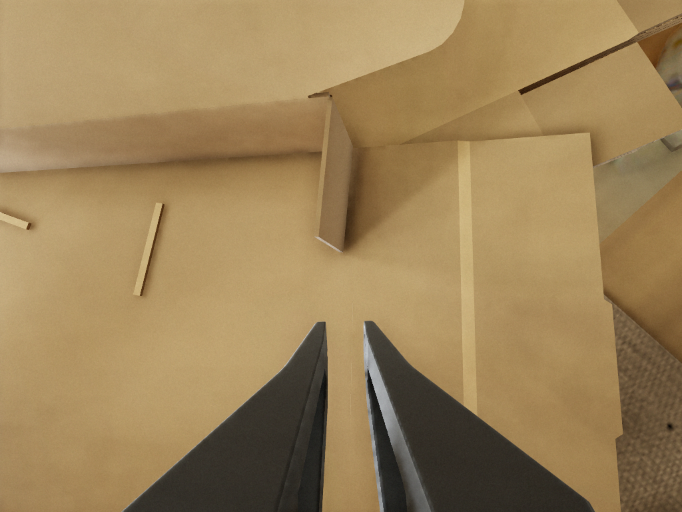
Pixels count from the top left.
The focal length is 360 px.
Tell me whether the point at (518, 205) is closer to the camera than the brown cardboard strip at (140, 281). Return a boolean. True
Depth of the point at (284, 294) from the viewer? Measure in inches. 6.9 in, roughly.
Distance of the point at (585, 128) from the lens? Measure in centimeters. Close to 15.9 cm.
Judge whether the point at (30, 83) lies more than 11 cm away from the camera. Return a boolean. True
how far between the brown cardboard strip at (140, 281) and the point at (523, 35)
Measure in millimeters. I get 230 mm.
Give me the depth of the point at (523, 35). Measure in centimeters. I'd say 17.1 cm.
